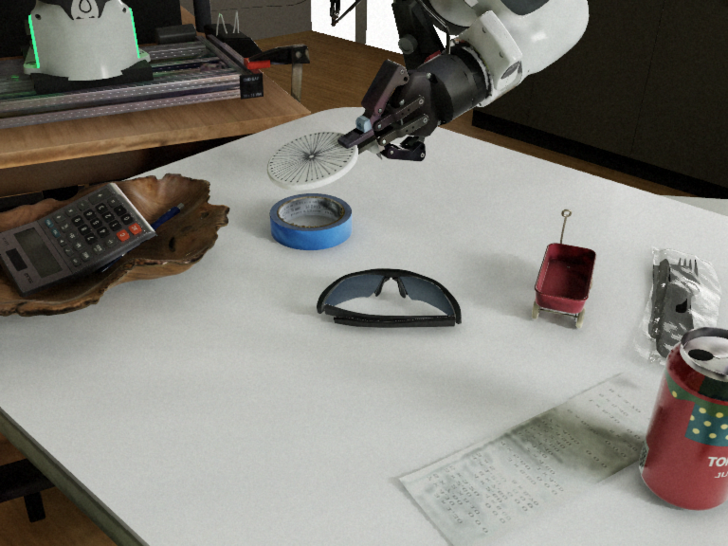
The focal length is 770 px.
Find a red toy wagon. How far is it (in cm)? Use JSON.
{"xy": [561, 266], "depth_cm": 78.4}
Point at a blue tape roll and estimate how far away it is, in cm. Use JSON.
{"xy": [284, 209], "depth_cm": 90.4}
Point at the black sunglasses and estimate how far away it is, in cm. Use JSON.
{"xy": [427, 294], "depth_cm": 76.4}
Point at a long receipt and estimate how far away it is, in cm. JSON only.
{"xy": [507, 486], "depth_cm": 56.5}
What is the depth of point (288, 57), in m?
1.270
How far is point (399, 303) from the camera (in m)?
0.771
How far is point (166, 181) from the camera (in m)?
0.901
